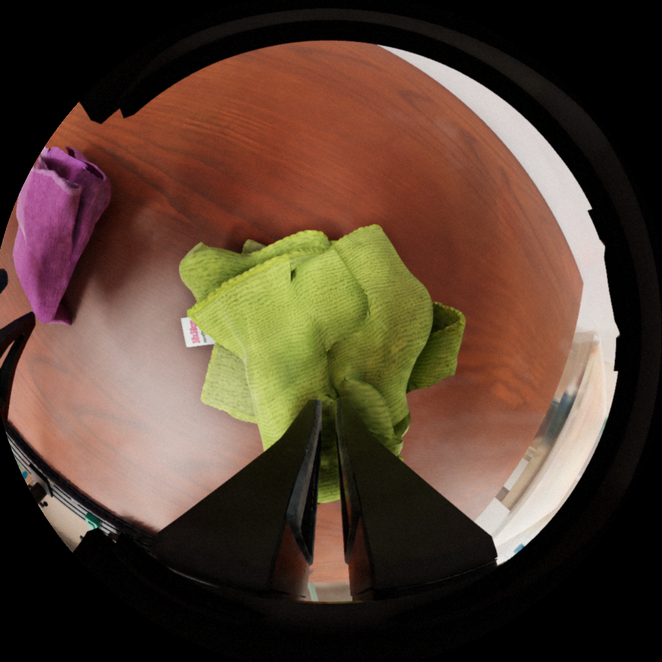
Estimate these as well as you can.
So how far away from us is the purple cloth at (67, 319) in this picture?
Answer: 114 mm
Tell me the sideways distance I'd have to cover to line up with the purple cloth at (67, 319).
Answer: left by 236 mm
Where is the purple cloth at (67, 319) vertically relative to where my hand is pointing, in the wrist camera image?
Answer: up by 32 mm
